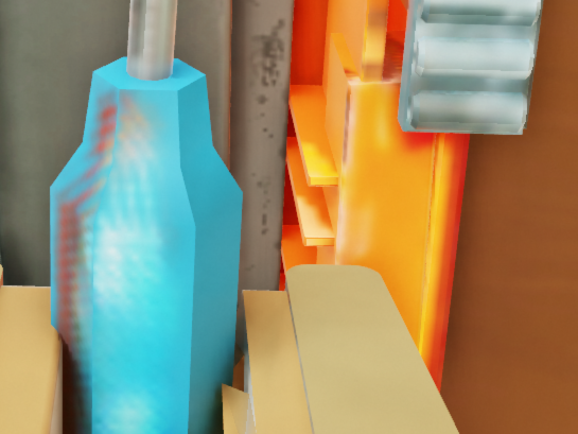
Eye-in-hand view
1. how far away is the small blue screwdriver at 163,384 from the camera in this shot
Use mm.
56mm
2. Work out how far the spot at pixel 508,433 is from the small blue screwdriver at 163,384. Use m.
0.062m
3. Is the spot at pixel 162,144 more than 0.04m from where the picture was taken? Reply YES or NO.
YES
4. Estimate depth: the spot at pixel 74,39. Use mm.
88mm
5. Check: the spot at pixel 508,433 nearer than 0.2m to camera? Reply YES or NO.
YES
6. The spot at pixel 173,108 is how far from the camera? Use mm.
52mm
